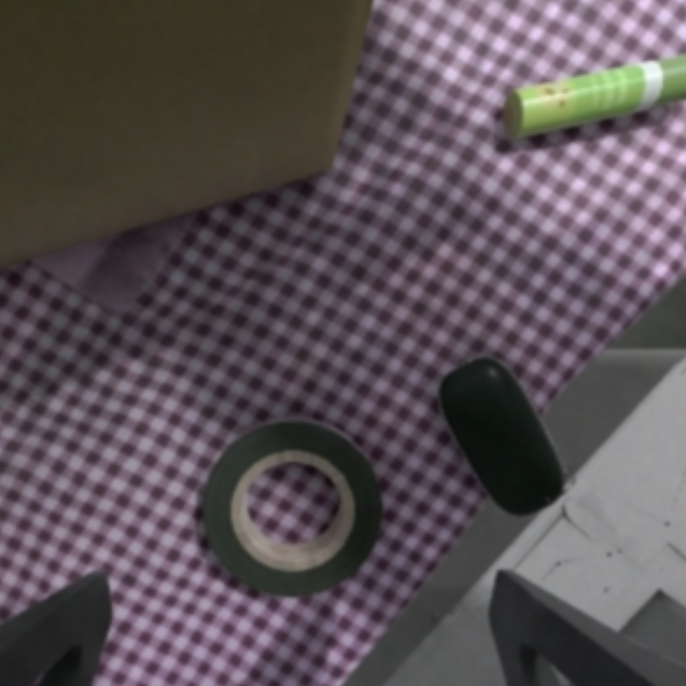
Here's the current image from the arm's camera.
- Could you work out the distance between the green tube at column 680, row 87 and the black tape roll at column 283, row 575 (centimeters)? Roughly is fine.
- Approx. 21 centimeters
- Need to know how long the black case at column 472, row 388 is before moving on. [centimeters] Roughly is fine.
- Approx. 6 centimeters
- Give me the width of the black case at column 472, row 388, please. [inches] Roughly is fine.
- Approx. 1 inch
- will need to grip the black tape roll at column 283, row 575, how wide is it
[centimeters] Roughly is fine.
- Approx. 6 centimeters
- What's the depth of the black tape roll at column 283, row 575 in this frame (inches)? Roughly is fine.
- Approx. 6 inches
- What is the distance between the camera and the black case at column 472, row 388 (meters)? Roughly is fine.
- Approx. 0.16 meters
